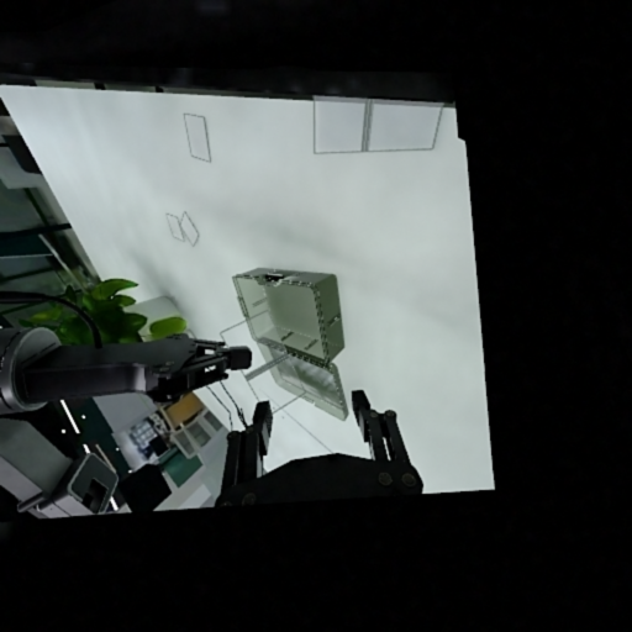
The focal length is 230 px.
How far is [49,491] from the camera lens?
17.4 cm

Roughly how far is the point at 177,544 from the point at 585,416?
0.092 ft

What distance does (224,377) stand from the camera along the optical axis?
7.71 inches

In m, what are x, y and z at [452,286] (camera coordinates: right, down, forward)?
(0.119, -0.025, 0.200)

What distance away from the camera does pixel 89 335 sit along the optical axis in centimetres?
53.1

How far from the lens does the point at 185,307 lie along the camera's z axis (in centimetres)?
68.0

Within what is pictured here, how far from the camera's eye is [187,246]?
1.610 ft

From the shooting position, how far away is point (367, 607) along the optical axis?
0.01 metres

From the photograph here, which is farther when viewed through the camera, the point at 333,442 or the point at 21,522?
the point at 333,442

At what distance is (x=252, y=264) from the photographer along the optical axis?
14.63 inches

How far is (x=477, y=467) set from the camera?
10.67 inches

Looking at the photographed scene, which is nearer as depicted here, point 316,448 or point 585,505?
point 585,505

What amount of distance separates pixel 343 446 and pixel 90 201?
1.14m

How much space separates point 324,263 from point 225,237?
20.6 cm

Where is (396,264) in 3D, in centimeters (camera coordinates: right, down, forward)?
(7.8, -5.0, 22.2)

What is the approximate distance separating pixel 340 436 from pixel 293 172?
0.44 metres

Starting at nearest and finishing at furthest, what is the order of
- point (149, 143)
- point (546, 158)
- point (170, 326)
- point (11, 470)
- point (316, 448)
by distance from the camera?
point (546, 158) → point (11, 470) → point (149, 143) → point (316, 448) → point (170, 326)
